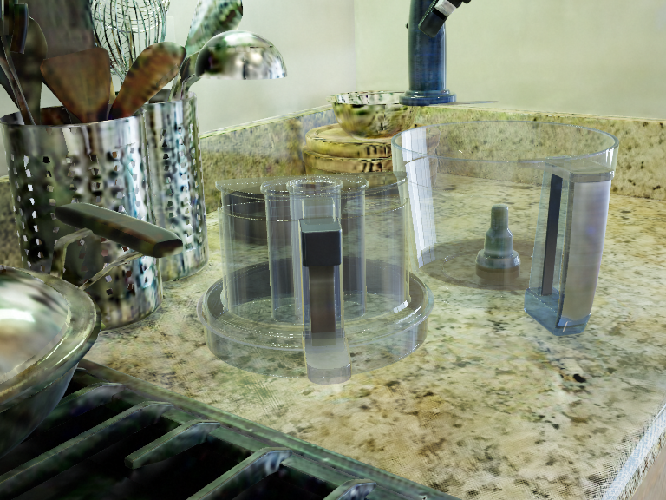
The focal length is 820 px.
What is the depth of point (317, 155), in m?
1.116
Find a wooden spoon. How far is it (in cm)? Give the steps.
Location: (157, 67)
Endpoints: (130, 65), (155, 94)
Size in pixels = √((155 - 130)² + (94 - 65)²) = 38 px
Real size ≈ 3.3 cm
Depth = focal length · real size / size in pixels = 820 · 3.3 / 38 = 71.2 cm
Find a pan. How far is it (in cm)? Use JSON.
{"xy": [144, 243], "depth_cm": 51.1}
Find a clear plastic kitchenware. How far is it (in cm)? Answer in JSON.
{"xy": [348, 324], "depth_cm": 61.7}
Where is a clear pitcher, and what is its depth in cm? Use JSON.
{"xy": [548, 183], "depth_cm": 66.2}
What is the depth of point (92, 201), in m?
0.671
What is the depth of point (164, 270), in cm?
81.5
